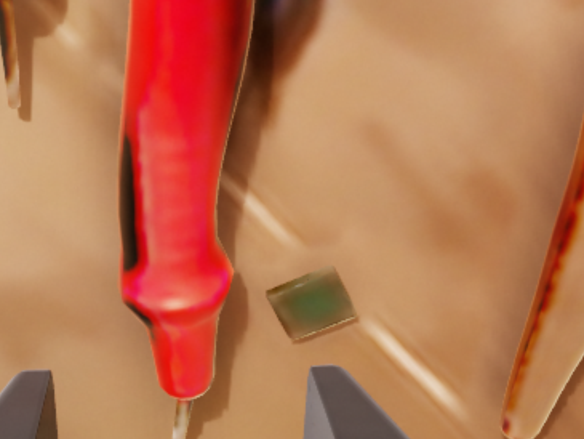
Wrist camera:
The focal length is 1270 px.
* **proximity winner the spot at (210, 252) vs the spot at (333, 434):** The spot at (333, 434)
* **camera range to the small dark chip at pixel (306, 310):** 15.5 centimetres
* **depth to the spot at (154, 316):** 14.0 centimetres
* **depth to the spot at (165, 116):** 12.6 centimetres
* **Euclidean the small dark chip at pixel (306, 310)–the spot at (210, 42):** 4.4 centimetres
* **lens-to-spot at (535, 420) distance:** 16.1 centimetres
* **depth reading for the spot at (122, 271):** 14.2 centimetres
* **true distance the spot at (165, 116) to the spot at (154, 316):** 2.5 centimetres
